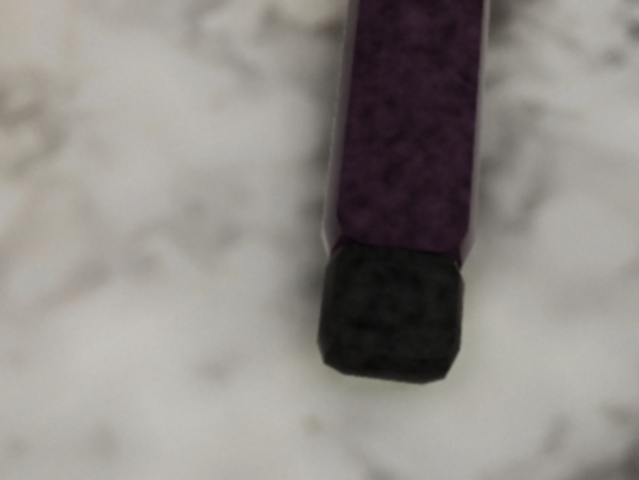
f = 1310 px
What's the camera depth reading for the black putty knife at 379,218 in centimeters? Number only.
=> 16.9
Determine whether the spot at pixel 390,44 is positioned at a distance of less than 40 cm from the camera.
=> Yep
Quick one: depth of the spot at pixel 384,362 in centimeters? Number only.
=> 16.6
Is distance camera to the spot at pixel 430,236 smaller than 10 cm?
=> Nope
